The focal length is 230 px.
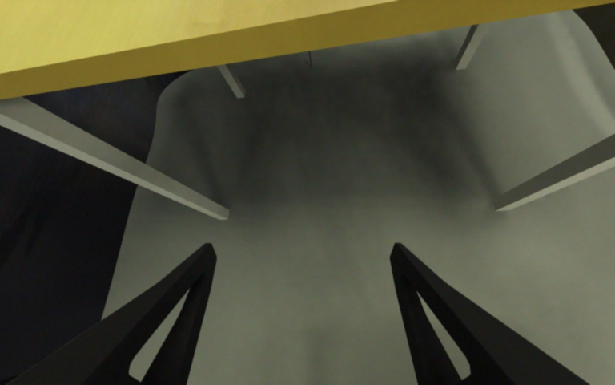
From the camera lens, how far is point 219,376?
0.744 metres

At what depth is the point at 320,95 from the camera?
1072 mm

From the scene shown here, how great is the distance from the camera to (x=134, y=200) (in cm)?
105.4

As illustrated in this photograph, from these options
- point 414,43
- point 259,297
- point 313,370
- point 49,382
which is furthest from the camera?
point 414,43

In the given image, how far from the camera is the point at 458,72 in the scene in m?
0.981

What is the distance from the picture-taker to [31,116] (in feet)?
1.179

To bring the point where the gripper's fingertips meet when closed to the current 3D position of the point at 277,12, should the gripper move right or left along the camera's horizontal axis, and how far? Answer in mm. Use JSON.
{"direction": "left", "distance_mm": 19}

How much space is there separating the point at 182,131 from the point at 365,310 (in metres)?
1.154

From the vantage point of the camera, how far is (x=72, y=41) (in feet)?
0.660

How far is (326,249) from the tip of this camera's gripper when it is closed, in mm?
723

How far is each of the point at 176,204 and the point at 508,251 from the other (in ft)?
4.154

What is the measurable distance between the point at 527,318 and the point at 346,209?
24.02 inches

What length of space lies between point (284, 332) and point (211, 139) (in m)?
0.890

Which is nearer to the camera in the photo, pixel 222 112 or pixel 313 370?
pixel 313 370

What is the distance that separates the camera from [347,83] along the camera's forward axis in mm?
1066

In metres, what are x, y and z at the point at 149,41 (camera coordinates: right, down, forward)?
(-0.126, -0.121, 0.180)

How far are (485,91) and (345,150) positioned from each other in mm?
619

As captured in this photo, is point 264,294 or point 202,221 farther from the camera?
point 202,221

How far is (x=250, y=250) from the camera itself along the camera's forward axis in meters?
0.872

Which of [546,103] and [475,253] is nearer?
[475,253]

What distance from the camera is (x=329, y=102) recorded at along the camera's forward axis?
104.9 centimetres

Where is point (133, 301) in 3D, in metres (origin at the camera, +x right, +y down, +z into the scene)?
(-0.062, 0.039, 0.080)

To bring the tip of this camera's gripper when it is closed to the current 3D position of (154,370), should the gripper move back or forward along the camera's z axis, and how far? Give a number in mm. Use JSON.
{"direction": "back", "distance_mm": 30}

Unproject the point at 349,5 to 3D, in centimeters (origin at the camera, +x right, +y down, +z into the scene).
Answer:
(2.9, -12.7, 15.3)

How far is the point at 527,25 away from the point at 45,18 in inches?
61.70

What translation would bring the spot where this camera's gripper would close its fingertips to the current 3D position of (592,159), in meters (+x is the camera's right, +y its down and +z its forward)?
(0.583, -0.100, 0.335)

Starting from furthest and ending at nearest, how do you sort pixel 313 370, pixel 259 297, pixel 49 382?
pixel 259 297
pixel 313 370
pixel 49 382
